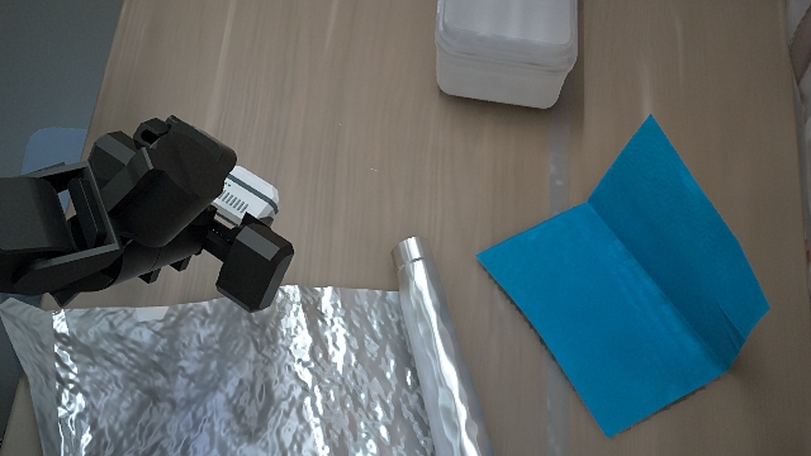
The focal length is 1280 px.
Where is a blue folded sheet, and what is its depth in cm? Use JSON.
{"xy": [606, 332], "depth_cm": 121.2}
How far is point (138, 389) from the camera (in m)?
1.103
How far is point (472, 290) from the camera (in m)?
1.220
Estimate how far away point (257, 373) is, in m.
1.119
